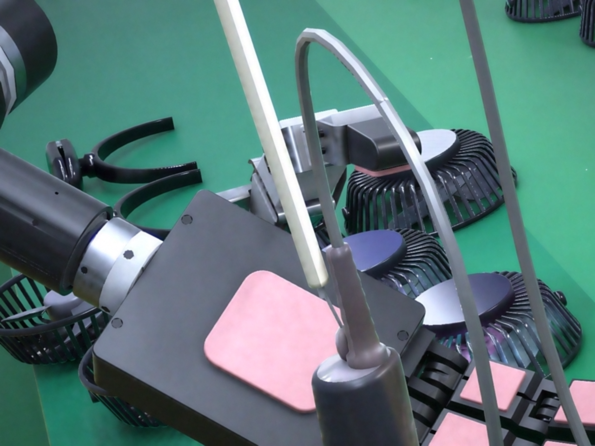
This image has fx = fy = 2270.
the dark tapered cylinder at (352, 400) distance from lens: 0.8 m
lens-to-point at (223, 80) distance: 2.3 m
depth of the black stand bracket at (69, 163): 2.1 m
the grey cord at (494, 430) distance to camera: 0.7 m
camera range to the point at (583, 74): 2.0 m
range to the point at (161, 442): 1.6 m
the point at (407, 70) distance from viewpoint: 2.2 m
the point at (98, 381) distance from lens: 1.1 m
